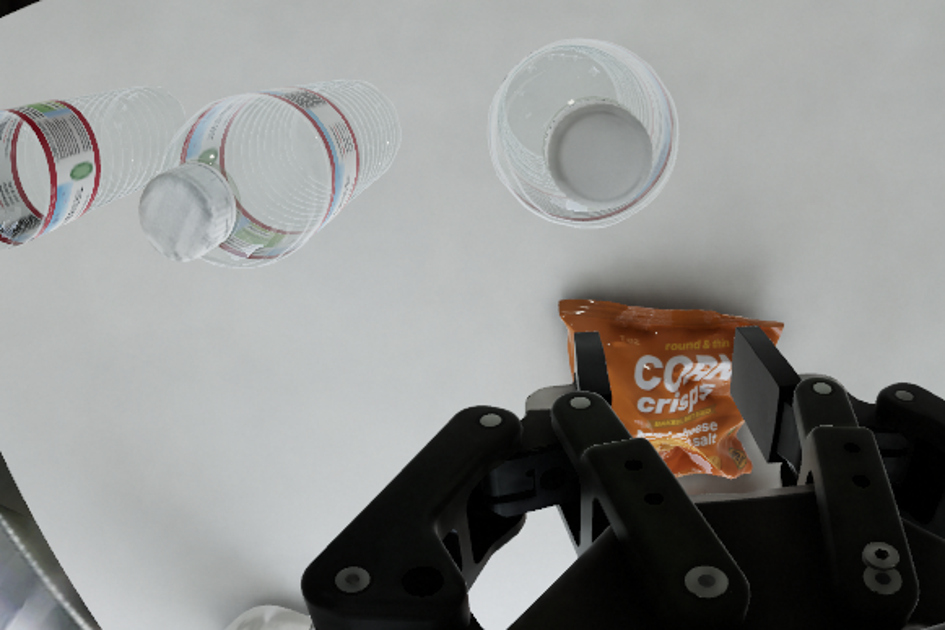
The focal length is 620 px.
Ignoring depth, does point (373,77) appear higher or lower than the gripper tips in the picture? higher
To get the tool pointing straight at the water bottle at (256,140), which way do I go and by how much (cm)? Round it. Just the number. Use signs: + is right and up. [-13, 6]
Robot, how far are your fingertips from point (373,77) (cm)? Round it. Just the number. 25
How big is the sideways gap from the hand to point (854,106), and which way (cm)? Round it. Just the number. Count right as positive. 16
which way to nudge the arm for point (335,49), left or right left
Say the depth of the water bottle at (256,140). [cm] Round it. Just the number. 18
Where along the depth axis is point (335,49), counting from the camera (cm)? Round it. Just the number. 32
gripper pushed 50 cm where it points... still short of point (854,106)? nope
